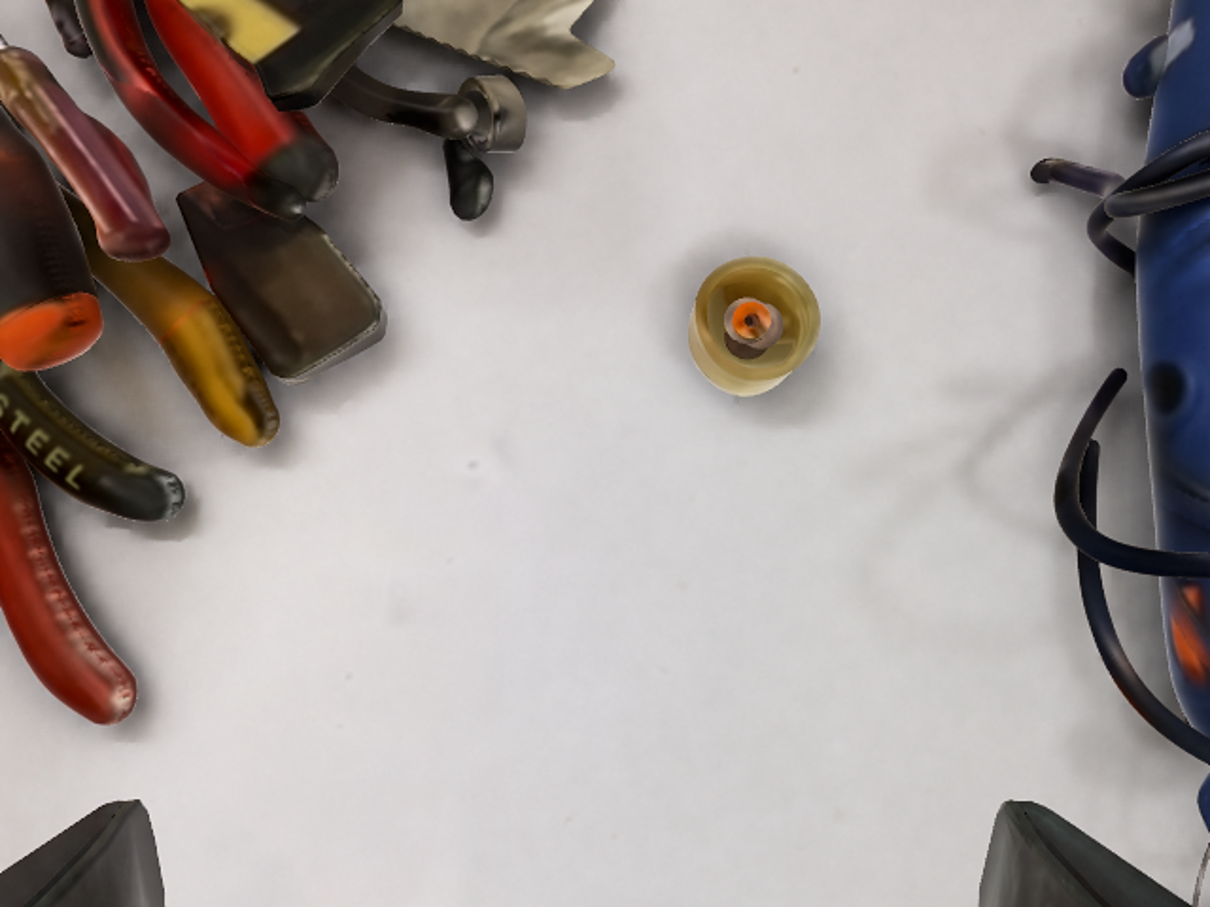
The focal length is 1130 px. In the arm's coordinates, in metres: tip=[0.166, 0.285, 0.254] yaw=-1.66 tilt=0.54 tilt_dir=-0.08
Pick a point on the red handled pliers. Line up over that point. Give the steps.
Red handled pliers: pixel (72, 660)
Where the gripper would land: (566, 672)
Error right in the picture ≈ -0.114 m
Error up in the picture ≈ 0.003 m
Picture right, in the arm's axes = (cos(yaw), sin(yaw)) = (cos(-1.66), sin(-1.66)) = (-0.089, -0.996)
Picture up, in the arm's axes = (-sin(yaw), cos(yaw)) = (0.996, -0.089)
Move = error right × picture right + error up × picture up = -0.114 × (-0.089, -0.996) + 0.003 × (0.996, -0.089) = (0.013, 0.113) m
Goal = tip + move = (0.166, 0.285) + (0.013, 0.113) = (0.179, 0.398) m
Distance to move = √(0.013² + 0.113²) = 0.114 m
Lined up before the move (within 0.02 m)? 0.114 ≥ 0.02, so no
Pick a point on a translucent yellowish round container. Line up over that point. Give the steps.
Translucent yellowish round container: pixel (796, 301)
Where the gripper would land: (566, 672)
Error right in the picture ≈ 0.055 m
Error up in the picture ≈ 0.091 m
Picture right, in the arm's axes = (cos(yaw), sin(yaw)) = (cos(-1.66), sin(-1.66)) = (-0.089, -0.996)
Picture up, in the arm's axes = (-sin(yaw), cos(yaw)) = (0.996, -0.089)
Move = error right × picture right + error up × picture up = 0.055 × (-0.089, -0.996) + 0.091 × (0.996, -0.089) = (0.086, -0.063) m
Goal = tip + move = (0.166, 0.285) + (0.086, -0.063) = (0.252, 0.222) m
Distance to move = √(0.086² + (-0.063)²) = 0.107 m
Lined up before the move (within 0.02 m)? 0.107 ≥ 0.02, so no
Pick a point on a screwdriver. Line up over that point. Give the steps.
Screwdriver: pixel (29, 80)
Where the gripper would land: (566, 672)
Error right in the picture ≈ -0.122 m
Error up in the picture ≈ 0.134 m
Picture right, in the arm's axes = (cos(yaw), sin(yaw)) = (cos(-1.66), sin(-1.66)) = (-0.089, -0.996)
Picture up, in the arm's axes = (-sin(yaw), cos(yaw)) = (0.996, -0.089)
Move = error right × picture right + error up × picture up = -0.122 × (-0.089, -0.996) + 0.134 × (0.996, -0.089) = (0.144, 0.110) m
Goal = tip + move = (0.166, 0.285) + (0.144, 0.110) = (0.310, 0.395) m
Distance to move = √(0.144² + 0.110²) = 0.181 m
Lined up before the move (within 0.02 m)? 0.181 ≥ 0.02, so no
